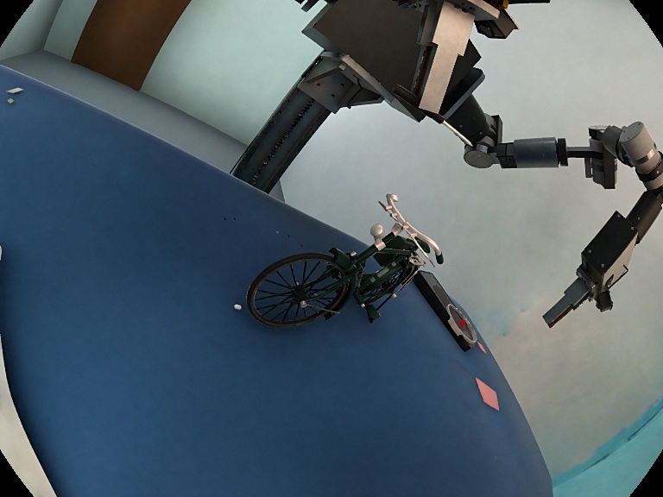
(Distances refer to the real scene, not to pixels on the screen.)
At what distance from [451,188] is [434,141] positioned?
1.016 ft

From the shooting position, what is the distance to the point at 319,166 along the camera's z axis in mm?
1966

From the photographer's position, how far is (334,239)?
354mm

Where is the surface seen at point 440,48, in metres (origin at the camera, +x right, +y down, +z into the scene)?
(0.070, -0.128, 0.128)

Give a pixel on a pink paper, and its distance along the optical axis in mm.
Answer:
(485,393), 311 mm

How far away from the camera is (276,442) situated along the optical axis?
11.6 cm

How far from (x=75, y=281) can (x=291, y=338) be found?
0.477ft

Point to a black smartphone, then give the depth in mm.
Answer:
(438, 293), 444 mm

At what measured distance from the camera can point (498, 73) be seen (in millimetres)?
964

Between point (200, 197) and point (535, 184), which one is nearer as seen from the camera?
point (200, 197)

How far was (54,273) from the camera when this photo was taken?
0.084m

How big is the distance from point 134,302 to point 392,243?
20.2 centimetres

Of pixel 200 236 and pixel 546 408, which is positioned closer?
pixel 200 236

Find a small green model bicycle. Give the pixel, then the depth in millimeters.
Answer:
(299, 296), 161 millimeters

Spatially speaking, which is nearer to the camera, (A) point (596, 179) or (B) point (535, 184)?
(A) point (596, 179)

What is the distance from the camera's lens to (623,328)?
40.0cm

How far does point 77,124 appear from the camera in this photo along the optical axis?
0.477ft

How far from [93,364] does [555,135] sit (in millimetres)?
1255

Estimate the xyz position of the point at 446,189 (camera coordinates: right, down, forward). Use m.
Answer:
(0.496, -0.254, 1.058)

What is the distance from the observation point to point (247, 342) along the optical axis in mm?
154
